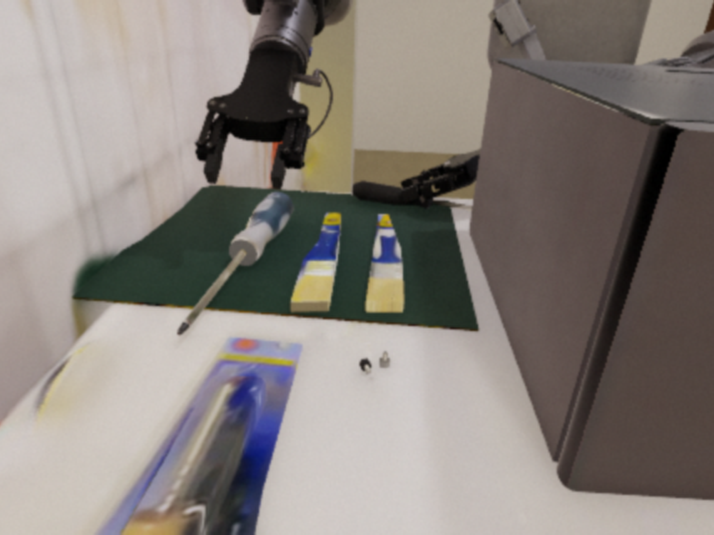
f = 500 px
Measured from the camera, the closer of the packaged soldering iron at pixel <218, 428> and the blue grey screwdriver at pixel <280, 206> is the packaged soldering iron.
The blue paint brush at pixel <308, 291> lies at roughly 39 centimeters from the camera.
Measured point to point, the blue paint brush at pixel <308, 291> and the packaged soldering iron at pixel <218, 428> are 16 centimeters apart.
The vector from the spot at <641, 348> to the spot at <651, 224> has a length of 6 centimeters.
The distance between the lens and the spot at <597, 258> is 22 centimeters.
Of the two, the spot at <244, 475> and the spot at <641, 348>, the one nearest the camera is the spot at <641, 348>.
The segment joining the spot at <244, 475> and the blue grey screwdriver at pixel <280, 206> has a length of 31 centimeters.
